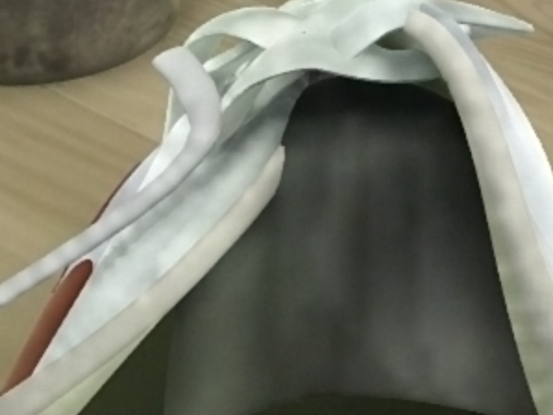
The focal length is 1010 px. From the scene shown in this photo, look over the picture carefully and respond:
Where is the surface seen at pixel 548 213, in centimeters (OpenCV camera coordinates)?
(2.7, 0.1, 10.1)

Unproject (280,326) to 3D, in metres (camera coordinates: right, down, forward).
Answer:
(0.000, 0.012, 0.105)

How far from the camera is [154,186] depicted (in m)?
0.113

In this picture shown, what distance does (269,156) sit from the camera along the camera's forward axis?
0.115 metres

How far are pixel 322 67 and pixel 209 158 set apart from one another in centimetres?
1.9

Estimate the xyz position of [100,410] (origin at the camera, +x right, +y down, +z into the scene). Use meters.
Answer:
(-0.026, 0.030, 0.154)

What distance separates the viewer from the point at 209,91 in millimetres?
115

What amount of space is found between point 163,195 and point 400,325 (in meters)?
0.030

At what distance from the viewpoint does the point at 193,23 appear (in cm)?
33.3

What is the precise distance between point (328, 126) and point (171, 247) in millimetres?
26

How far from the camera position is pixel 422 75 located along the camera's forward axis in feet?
0.360

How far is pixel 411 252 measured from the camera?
106 mm

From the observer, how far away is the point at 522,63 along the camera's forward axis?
324mm

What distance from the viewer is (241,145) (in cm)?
11.7

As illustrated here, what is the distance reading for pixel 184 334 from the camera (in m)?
0.109

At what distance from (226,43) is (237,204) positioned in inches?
8.75

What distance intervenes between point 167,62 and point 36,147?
16.8cm
